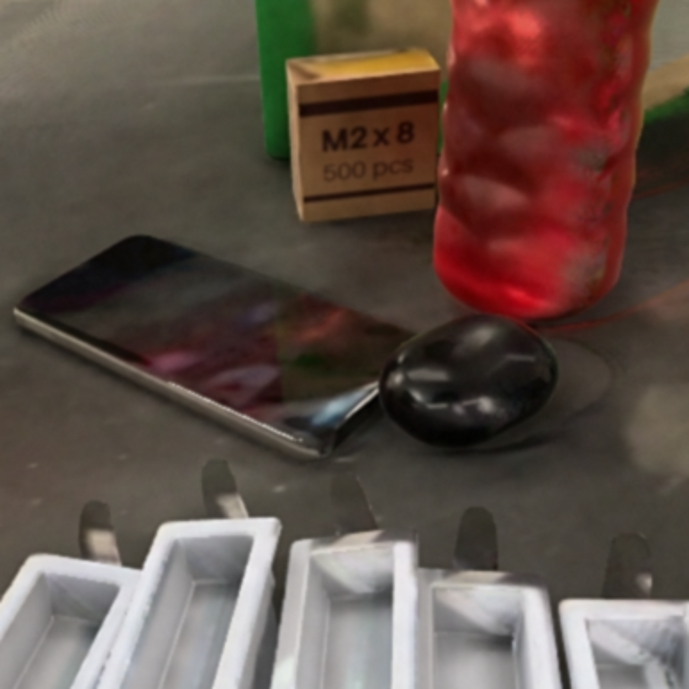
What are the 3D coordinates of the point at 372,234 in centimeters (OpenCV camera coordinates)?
(1.3, -5.2, 48.0)

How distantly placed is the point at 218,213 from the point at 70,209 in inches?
3.14

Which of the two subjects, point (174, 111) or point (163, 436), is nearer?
point (163, 436)

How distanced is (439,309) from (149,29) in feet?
1.44

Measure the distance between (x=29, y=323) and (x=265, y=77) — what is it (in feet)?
0.64

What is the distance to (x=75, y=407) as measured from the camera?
37.4 cm

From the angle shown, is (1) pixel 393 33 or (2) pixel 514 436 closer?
(2) pixel 514 436

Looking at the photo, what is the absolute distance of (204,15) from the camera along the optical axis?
0.77 meters

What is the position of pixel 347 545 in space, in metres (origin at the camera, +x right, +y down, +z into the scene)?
(0.001, 0.053, 0.257)

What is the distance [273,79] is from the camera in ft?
1.71

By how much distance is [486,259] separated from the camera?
0.39 meters

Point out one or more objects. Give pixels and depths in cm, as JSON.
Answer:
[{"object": "long narrow container", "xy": [350, 664], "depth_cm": 24.4}, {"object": "black phone", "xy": [195, 350], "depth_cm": 38.6}, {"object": "glossy black ovoid", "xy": [484, 361], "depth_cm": 34.3}, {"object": "small cardboard box", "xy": [372, 134], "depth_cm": 46.9}]

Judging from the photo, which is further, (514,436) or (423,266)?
(423,266)

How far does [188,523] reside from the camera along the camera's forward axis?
0.26 m

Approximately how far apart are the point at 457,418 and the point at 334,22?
256mm

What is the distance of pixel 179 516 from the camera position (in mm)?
325

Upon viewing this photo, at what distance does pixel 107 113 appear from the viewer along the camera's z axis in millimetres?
618

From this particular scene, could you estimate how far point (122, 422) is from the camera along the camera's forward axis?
366mm
